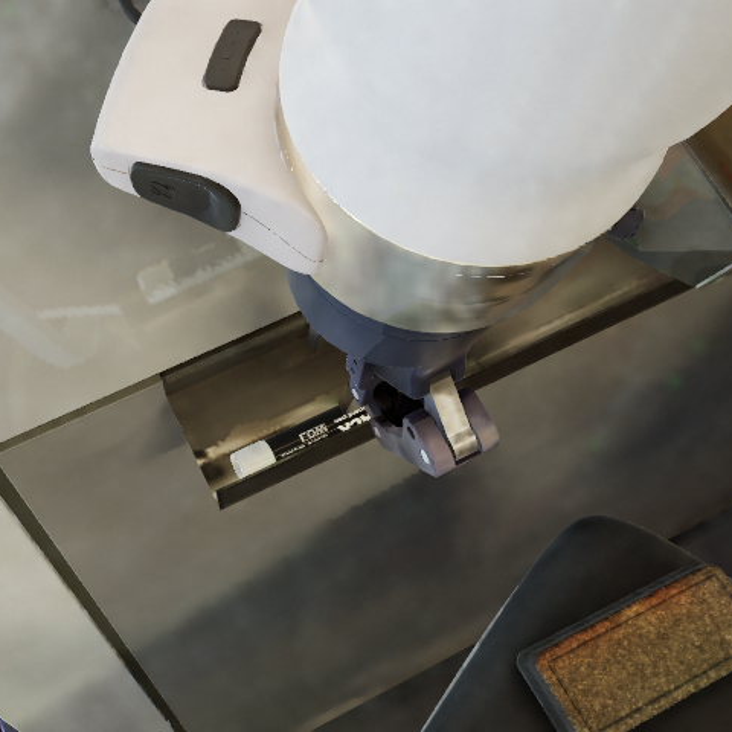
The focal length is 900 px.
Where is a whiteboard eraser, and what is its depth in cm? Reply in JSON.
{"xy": [612, 674], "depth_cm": 47.6}
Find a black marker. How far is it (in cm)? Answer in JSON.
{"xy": [305, 436], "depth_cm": 43.4}
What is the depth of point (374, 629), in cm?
98.7
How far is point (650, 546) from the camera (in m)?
0.553
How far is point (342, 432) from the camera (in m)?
0.436
